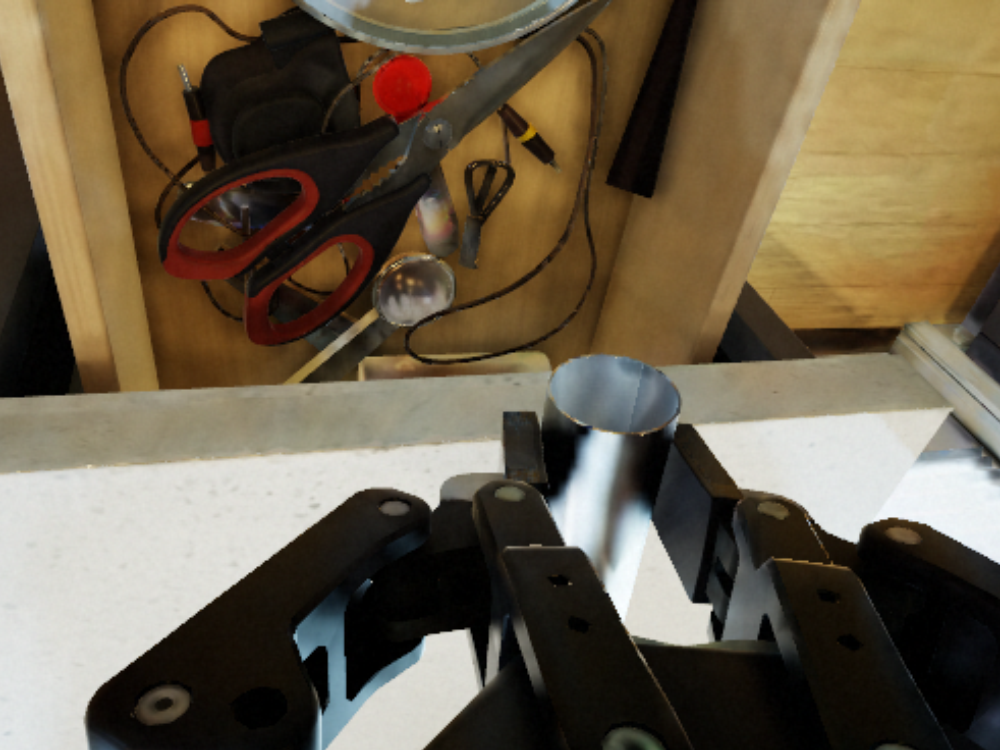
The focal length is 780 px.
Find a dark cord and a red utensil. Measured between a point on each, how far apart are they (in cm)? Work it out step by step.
Dark cord: pixel (575, 210), depth ≈ 36.8 cm
Red utensil: pixel (410, 92), depth ≈ 33.3 cm
Difference in the image plane ≈ 8.6 cm
Depth difference = 36.8 − 33.3 = 3.5 cm
Total distance = √(difference in the image plane² + depth difference²) = √(8.6² + 3.5²) = 9.3 cm
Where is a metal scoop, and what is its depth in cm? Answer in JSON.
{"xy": [410, 296], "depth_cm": 39.8}
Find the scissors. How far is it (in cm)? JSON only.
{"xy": [481, 94], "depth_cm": 32.7}
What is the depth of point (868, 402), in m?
0.31
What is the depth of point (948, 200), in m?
1.45
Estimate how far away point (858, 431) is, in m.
0.31
